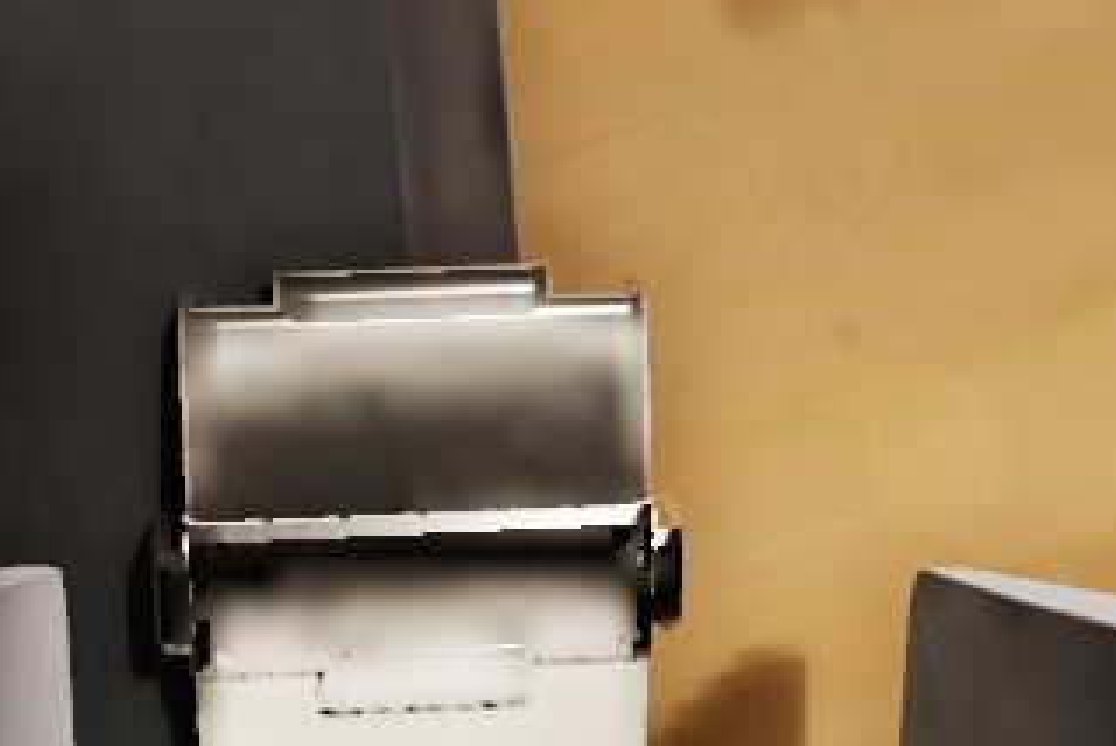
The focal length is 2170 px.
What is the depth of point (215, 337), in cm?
10.0
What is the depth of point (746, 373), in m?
0.109
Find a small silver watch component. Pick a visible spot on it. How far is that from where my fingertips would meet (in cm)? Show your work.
Where the fingertips would meet: at (486, 699), depth ≈ 10.2 cm
Small silver watch component: at (456, 558), depth ≈ 10.1 cm
Forward = object depth - fingertip depth = 10.1 - 10.2 = -0.1 cm
Right of the fingertips ≈ -0.1 cm
Down from the fingertips ≈ -0.7 cm
Distance = sqrt(forward^2 + right^2 + down^2) = sqrt((-0.1)^2 + (-0.1)^2 + (-0.7)^2) = 0.7 cm
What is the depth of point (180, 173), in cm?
10.2
